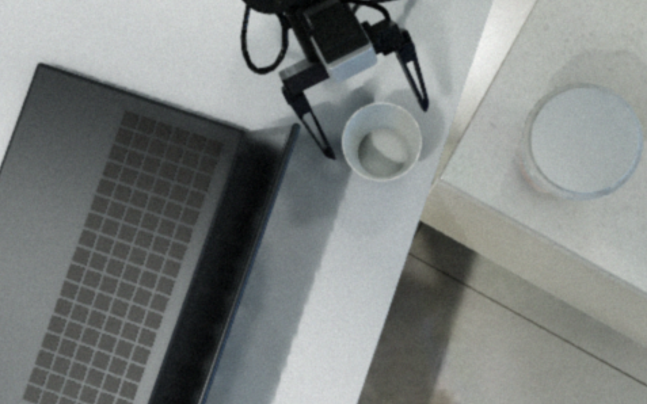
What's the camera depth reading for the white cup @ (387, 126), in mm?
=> 934 millimetres
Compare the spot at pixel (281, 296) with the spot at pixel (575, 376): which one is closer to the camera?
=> the spot at pixel (281, 296)
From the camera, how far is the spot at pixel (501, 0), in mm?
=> 1700 millimetres
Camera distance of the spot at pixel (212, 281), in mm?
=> 819 millimetres
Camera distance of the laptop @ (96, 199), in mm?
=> 944 millimetres
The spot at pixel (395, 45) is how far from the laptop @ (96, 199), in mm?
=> 360 millimetres
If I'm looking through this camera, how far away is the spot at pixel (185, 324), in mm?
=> 881 millimetres
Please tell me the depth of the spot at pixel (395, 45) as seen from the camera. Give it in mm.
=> 809 millimetres
